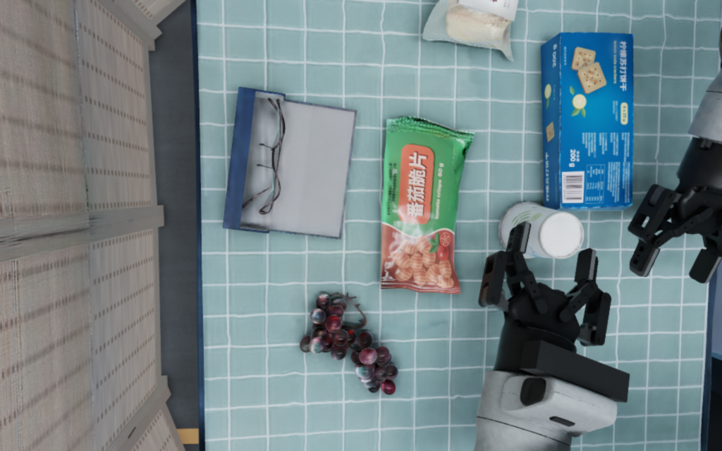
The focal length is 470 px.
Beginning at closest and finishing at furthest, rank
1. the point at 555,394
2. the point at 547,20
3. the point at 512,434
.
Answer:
the point at 555,394 < the point at 512,434 < the point at 547,20

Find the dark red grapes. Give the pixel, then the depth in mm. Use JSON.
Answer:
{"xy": [370, 366], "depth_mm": 540}

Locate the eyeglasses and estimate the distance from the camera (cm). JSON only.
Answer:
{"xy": [266, 208], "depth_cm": 55.7}

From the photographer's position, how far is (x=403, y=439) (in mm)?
604

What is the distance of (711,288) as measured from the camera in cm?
64.9

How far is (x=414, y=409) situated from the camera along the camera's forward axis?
60.3 centimetres

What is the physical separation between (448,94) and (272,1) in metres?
0.239

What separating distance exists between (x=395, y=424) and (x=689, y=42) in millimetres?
634

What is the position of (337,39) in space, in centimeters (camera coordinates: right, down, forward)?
(-2.8, -22.4, 56.2)

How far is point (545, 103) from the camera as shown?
58.7 centimetres

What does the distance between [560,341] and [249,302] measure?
34.9 centimetres

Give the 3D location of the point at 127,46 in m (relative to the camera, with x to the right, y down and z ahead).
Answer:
(-0.535, -0.412, 1.071)

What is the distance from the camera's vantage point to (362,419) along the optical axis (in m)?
0.596

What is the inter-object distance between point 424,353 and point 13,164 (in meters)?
0.623

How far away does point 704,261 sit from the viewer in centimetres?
55.9

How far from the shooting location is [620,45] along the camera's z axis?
0.553 meters

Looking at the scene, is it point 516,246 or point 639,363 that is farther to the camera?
point 639,363

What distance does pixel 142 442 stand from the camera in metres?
1.082

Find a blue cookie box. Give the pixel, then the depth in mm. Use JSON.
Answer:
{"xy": [577, 159], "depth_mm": 556}

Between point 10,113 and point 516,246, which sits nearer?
point 516,246
